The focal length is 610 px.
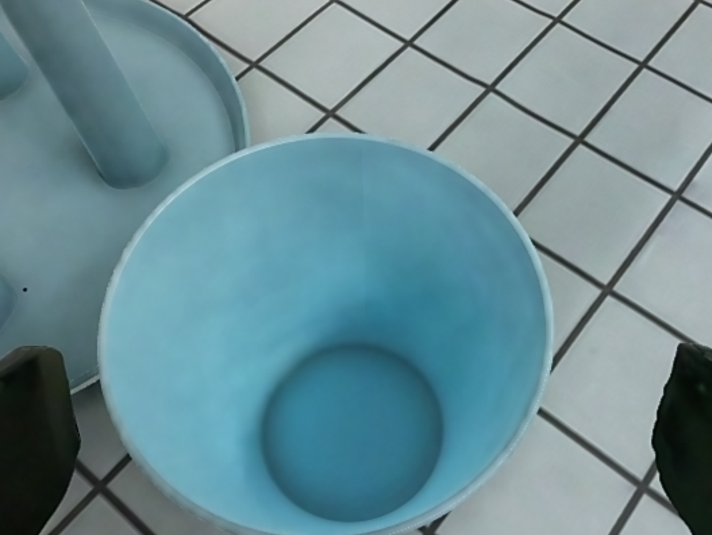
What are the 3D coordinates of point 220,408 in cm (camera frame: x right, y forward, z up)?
(-3.2, 14.6, -3.4)

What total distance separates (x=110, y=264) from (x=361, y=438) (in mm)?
100

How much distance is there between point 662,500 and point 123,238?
0.183m

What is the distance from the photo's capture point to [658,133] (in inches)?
8.75

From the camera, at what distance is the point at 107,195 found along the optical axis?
0.215 metres

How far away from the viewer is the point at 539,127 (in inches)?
8.91

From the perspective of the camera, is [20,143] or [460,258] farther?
[20,143]

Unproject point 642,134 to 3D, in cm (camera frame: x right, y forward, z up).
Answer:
(10.6, 22.2, 4.8)

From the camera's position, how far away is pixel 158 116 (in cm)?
23.2

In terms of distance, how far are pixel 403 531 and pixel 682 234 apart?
0.164 m

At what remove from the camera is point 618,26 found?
0.250 metres

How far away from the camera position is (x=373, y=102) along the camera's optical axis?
23.5 centimetres

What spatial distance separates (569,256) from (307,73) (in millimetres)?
122

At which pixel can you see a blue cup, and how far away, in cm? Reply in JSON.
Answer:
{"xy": [388, 334], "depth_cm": 17.4}

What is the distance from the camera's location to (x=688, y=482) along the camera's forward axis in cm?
9.1

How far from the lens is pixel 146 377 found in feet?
0.367
